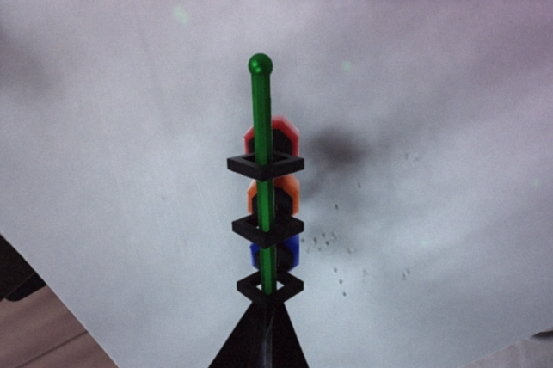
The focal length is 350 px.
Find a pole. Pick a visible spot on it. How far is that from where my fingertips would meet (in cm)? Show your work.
Where the fingertips would meet: pixel (271, 313), depth ≈ 10.2 cm
Pole: pixel (258, 61), depth ≈ 7.3 cm
Ahead = object depth − fingertip depth = 7.3 − 10.2 = -2.9 cm
Right of the fingertips ≈ 0.0 cm
Down from the fingertips ≈ -6.3 cm
Total distance = √(ahead² + right² + down²) = √((-2.9)² + 0.0² + (-6.3)²) = 6.9 cm
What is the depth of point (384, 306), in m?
0.159
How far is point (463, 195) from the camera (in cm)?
14.1
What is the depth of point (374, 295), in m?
0.157
